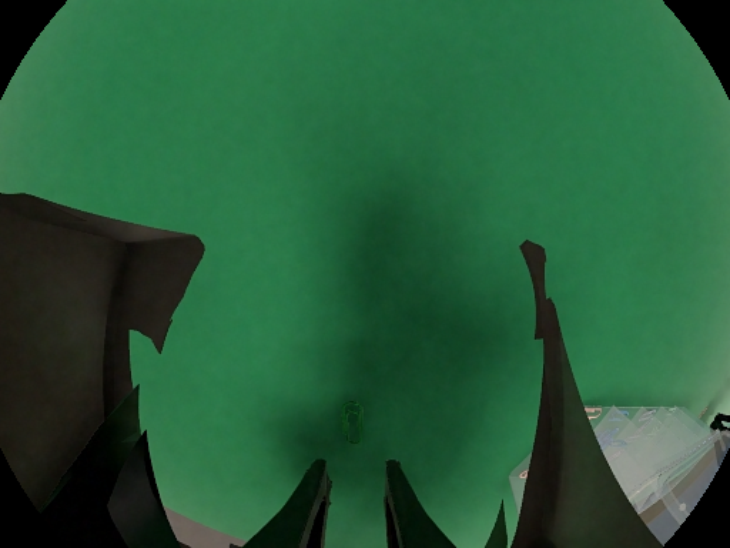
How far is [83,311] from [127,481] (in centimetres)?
1.1

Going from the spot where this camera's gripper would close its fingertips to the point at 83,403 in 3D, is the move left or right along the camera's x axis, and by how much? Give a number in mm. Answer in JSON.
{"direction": "left", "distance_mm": 16}

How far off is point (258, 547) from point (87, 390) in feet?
0.21

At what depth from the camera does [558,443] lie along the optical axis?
1.3 centimetres

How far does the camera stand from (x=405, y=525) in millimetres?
52

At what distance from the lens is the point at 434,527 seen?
1.97 inches

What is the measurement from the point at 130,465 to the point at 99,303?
11mm

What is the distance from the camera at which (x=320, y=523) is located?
7.0cm

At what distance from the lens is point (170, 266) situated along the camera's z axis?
0.049 feet

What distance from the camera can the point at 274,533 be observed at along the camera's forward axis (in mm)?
46

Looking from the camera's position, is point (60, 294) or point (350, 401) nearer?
point (60, 294)

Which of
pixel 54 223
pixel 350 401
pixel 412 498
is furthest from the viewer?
pixel 350 401

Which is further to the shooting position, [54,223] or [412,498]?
[412,498]

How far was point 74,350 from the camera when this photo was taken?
1.0 cm

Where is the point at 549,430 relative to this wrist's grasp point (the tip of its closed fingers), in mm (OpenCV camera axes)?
(15, -66, -77)

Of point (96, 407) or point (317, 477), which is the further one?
point (317, 477)

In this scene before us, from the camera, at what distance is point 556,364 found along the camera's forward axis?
1.4 cm

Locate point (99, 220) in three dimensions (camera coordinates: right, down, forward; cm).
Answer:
(-1.5, -0.3, 1.1)

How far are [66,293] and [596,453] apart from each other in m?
0.03

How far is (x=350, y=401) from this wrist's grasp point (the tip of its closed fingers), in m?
0.03

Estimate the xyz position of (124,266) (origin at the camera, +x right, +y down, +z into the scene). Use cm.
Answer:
(-1.7, -0.1, 1.5)

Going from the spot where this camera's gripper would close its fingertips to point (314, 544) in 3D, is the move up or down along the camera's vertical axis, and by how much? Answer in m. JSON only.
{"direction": "down", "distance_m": 0.018}

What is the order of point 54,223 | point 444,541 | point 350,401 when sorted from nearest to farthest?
point 54,223 < point 444,541 < point 350,401

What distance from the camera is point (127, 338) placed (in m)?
0.01

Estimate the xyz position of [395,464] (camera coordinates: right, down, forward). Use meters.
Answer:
(0.011, 0.069, 0.084)
